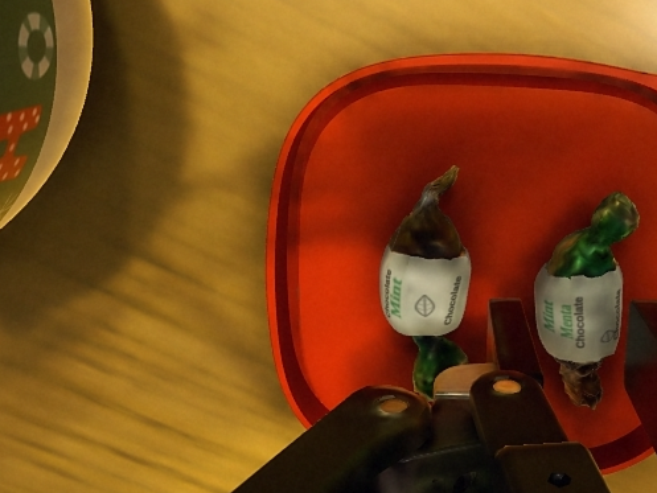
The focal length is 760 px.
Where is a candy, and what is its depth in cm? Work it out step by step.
Pixel: (582, 294)
Edge pixels: (534, 288), (622, 303)
Size in pixels = sqrt((622 - 534)**2 + (303 - 288)**2) = 89 px
Physical size ~ 2.1 cm
Distance = focal length * physical size / size in pixels = 760 * 2.1 / 89 = 17.9 cm
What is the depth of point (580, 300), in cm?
17.4
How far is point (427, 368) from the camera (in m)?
0.187
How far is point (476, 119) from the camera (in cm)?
18.2
